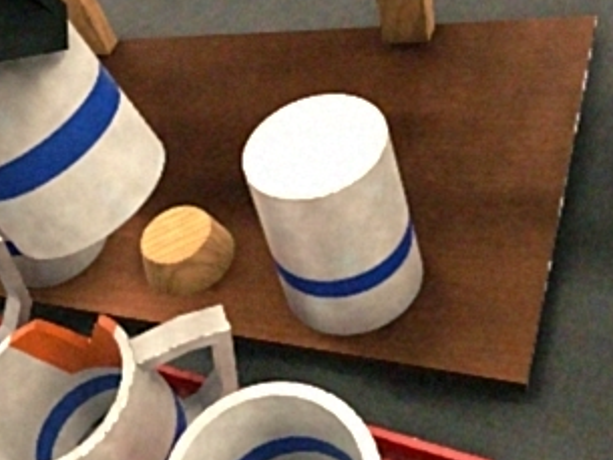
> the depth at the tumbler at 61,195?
That's 167 millimeters.
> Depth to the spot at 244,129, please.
Around 328 millimeters.
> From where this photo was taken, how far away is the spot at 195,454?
The depth is 156 millimeters.
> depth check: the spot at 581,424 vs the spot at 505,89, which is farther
That's the spot at 505,89.
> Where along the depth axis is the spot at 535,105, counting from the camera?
Approximately 291 millimeters.
